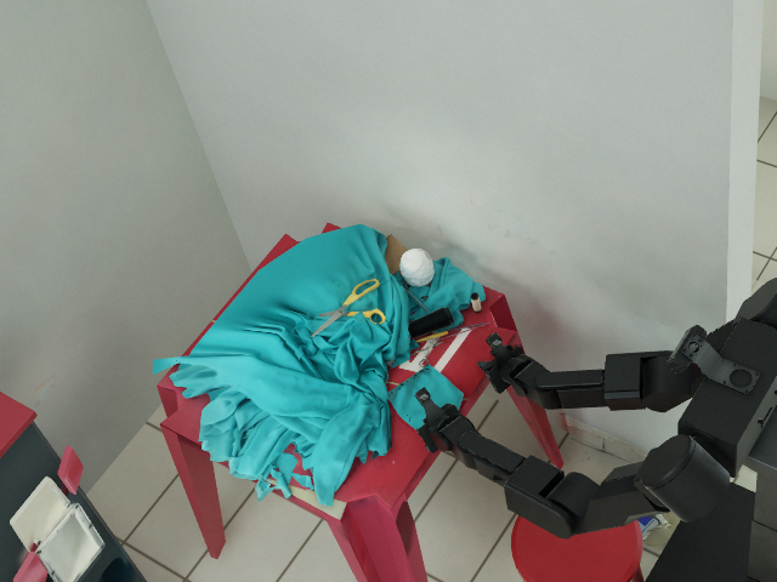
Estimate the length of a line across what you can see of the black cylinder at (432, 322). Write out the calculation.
Actual span ≈ 10.9 cm
Opposite edges: (409, 333), (451, 314)
Apparent span = √((451 - 409)² + (333 - 314)²) = 46 px
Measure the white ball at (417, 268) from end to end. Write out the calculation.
Actual span ≈ 9.2 cm
Opposite edges: (408, 251), (425, 284)
Apparent span = √((425 - 408)² + (284 - 251)²) = 37 px
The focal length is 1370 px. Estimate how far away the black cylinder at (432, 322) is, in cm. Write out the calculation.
Distance = focal length × actual span / apparent span = 1370 × 10.9 / 46 = 324.6 cm
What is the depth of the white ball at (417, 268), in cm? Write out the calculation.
Distance = focal length × actual span / apparent span = 1370 × 9.2 / 37 = 340.6 cm
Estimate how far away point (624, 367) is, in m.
2.912
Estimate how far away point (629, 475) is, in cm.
251.7
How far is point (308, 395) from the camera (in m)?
3.185
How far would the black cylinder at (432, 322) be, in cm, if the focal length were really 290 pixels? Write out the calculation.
Distance = focal length × actual span / apparent span = 290 × 10.9 / 46 = 68.7 cm
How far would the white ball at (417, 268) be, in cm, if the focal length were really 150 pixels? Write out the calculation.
Distance = focal length × actual span / apparent span = 150 × 9.2 / 37 = 37.3 cm
